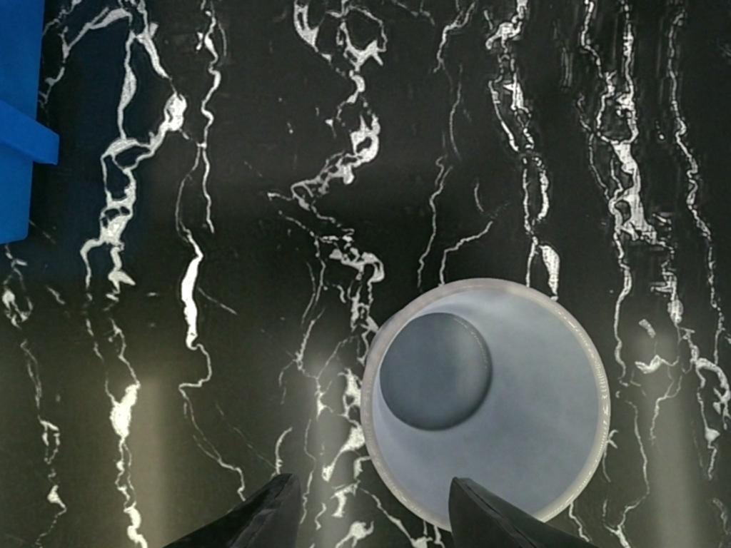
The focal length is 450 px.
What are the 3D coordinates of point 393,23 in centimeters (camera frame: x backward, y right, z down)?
(-25.8, 1.6, -14.4)

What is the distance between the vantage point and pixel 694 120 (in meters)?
0.264

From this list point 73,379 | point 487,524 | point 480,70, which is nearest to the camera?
point 487,524

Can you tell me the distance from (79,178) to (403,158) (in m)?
0.177

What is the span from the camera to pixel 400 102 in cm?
25.5

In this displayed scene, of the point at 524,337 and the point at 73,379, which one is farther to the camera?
the point at 73,379

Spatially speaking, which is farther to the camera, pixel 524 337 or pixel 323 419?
pixel 323 419

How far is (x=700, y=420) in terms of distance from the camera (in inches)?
9.83

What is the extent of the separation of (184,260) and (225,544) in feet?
0.639

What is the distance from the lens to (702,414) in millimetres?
250

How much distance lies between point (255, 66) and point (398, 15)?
0.088m

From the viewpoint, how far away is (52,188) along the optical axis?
0.240 meters

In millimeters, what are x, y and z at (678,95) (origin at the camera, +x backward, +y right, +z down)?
(-264, 185, -106)

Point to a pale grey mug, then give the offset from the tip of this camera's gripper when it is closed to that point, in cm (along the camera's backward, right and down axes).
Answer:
[517,365], offset (-8.4, 6.7, -1.0)

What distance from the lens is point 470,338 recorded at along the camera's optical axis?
240mm

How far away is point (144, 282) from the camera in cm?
23.9

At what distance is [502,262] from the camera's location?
25.1 cm

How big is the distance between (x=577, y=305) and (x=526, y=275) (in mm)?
33
